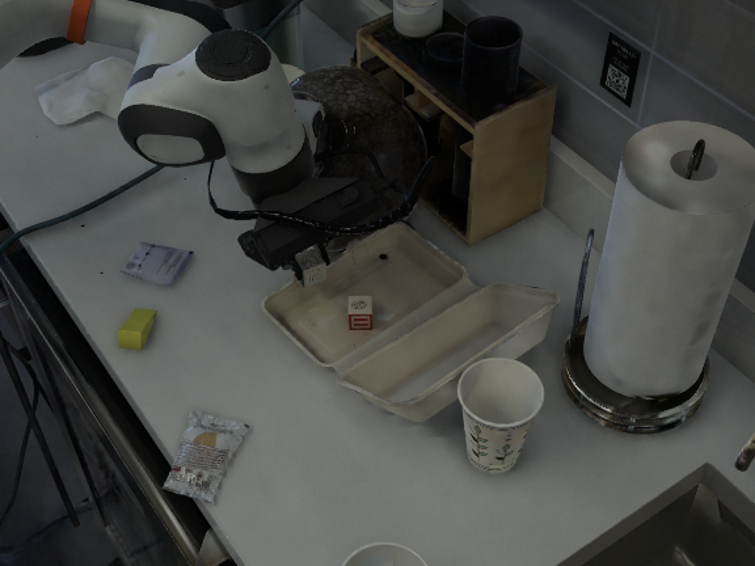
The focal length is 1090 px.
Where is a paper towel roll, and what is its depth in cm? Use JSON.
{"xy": [657, 372], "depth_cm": 117.5}
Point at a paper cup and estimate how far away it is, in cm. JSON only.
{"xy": [503, 391], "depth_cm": 119.2}
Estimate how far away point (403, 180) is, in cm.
139.9
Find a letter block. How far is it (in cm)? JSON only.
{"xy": [306, 262], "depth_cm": 131.6}
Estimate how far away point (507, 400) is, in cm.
119.8
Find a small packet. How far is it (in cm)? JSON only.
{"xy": [156, 266], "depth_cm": 142.8}
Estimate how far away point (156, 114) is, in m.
1.07
